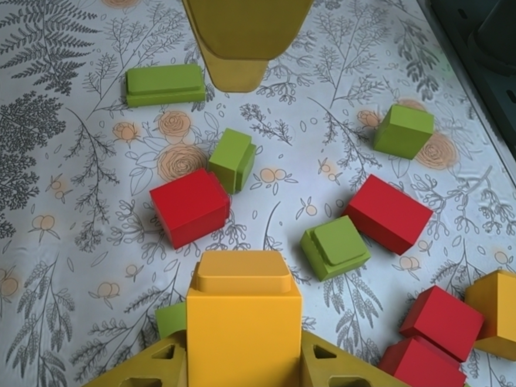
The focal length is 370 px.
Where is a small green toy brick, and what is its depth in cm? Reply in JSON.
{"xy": [413, 123], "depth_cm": 26.6}
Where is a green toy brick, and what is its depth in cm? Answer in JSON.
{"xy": [342, 238], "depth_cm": 23.0}
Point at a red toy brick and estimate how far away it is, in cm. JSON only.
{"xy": [203, 197], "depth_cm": 23.0}
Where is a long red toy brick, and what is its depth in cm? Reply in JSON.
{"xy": [391, 229], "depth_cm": 23.5}
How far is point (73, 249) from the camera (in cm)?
24.5
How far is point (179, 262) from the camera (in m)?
0.24
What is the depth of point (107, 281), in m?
0.24
